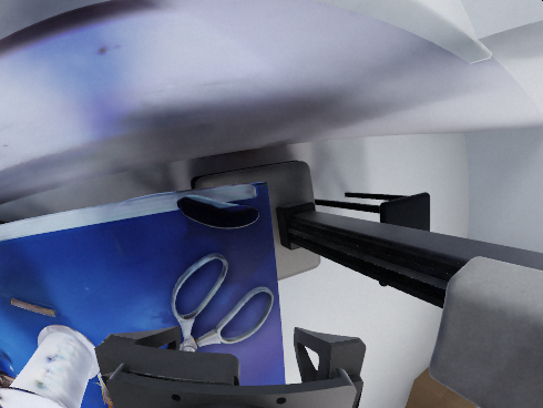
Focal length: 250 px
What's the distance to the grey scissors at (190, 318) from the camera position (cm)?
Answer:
25.0 centimeters
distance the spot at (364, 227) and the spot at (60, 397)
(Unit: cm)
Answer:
63.8 centimeters
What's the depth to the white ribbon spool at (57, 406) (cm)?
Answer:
10.2 centimeters
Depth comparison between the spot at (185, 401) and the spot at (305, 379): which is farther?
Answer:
the spot at (305, 379)
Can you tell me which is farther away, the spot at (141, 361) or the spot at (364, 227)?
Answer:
the spot at (364, 227)
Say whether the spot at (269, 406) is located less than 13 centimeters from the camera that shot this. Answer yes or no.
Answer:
yes
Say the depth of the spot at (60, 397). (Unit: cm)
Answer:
11.7 centimeters
